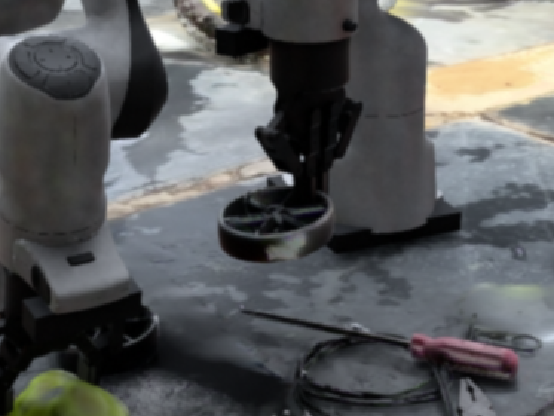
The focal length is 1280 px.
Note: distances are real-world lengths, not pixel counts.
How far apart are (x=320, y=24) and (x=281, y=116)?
0.312 ft

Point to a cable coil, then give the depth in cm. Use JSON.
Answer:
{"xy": [452, 410], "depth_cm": 117.6}

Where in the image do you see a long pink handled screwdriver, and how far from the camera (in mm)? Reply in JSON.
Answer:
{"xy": [496, 361], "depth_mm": 1223}

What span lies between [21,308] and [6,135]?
0.524 feet

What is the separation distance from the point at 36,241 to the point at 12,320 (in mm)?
98

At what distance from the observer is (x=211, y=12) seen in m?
2.250

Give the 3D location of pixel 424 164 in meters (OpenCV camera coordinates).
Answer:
(0.176, -0.053, 1.535)

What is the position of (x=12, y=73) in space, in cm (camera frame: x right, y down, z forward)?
(-19.3, -9.8, 93.0)

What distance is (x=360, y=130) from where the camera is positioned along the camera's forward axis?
1488 mm

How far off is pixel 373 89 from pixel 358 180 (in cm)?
11.3

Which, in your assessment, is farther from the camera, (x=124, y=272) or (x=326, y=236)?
(x=326, y=236)

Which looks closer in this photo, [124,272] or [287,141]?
[124,272]

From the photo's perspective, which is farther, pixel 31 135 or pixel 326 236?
pixel 326 236

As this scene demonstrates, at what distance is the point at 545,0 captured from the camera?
2731 mm

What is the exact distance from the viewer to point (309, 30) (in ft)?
3.679

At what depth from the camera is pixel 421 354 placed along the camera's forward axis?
125.6cm

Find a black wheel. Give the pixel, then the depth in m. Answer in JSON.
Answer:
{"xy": [254, 223], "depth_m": 1.198}

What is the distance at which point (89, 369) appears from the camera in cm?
112.4

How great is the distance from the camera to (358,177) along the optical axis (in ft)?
4.941

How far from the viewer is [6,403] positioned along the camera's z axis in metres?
1.093
